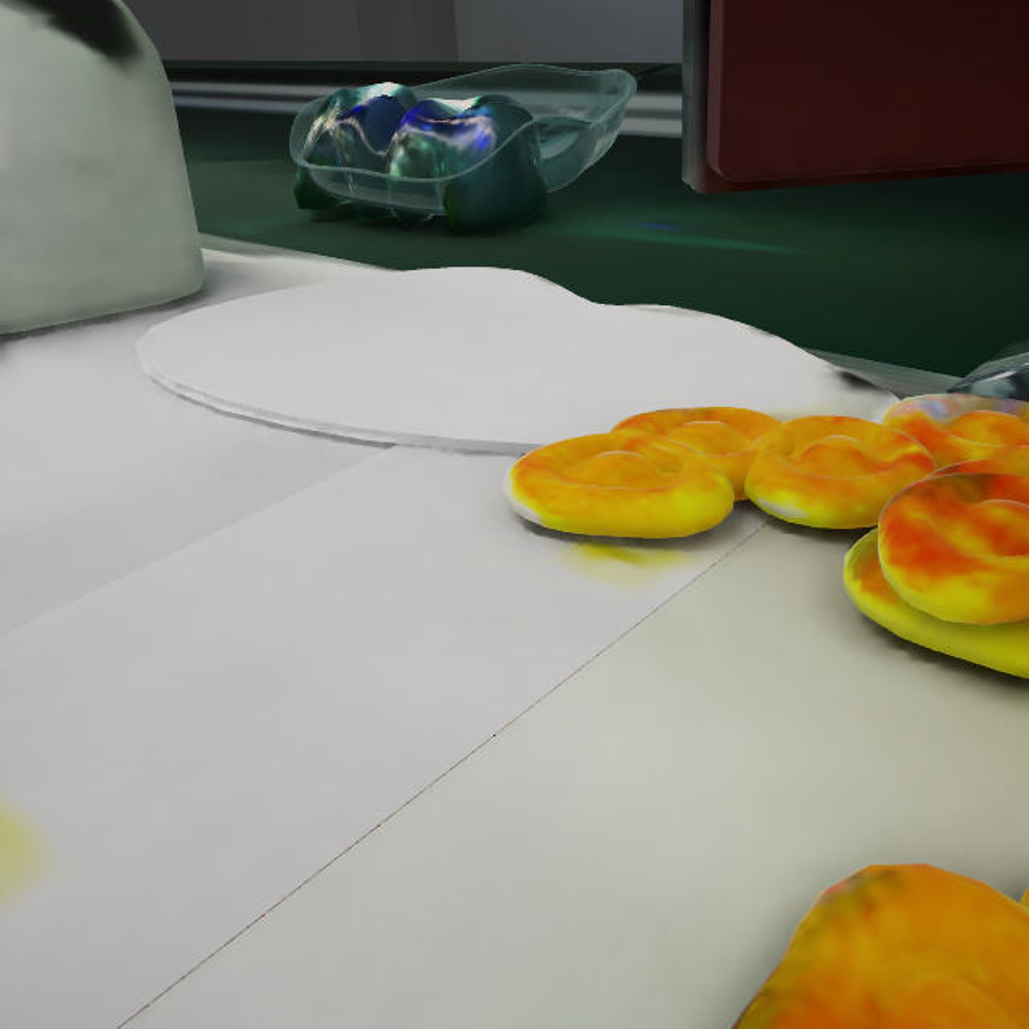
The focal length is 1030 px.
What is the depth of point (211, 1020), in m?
0.08
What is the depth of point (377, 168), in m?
0.35
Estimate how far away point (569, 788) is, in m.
0.10
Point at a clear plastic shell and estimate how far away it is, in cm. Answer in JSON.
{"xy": [454, 168], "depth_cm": 32.9}
